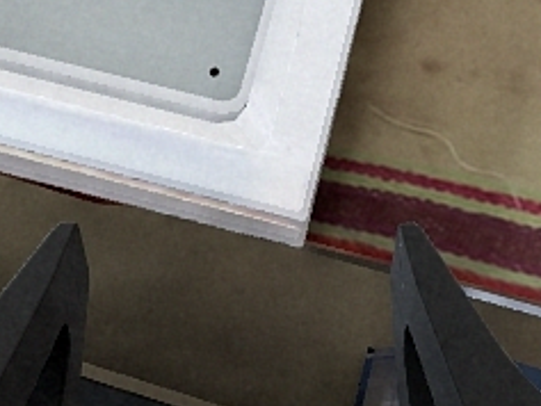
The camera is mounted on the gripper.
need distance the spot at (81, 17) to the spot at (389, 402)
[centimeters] About 61.6 centimeters
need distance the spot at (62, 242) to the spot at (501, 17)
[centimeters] About 18.2 centimeters
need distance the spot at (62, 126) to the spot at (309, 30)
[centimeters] About 5.9 centimeters
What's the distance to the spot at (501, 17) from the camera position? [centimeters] About 26.4 centimeters
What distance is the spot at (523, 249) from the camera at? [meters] About 0.250 meters
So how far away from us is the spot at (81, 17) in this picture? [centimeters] About 21.7 centimeters
